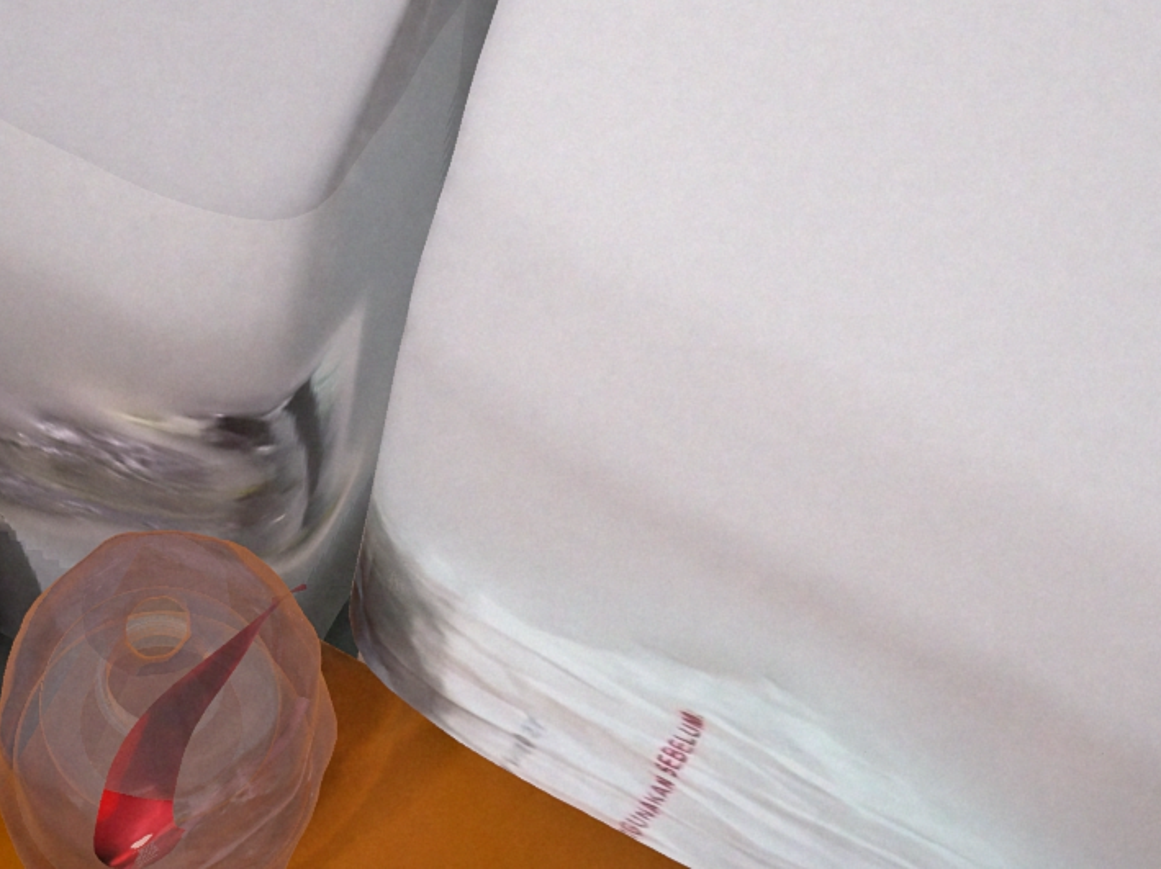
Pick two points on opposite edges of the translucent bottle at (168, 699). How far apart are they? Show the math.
True size ≈ 11.0 cm
Endpoints: (0, 699), (330, 699)
Size in the image = 330 - 0 = 330 px
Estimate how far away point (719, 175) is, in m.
0.848
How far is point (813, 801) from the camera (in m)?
1.054
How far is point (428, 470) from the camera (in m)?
1.008
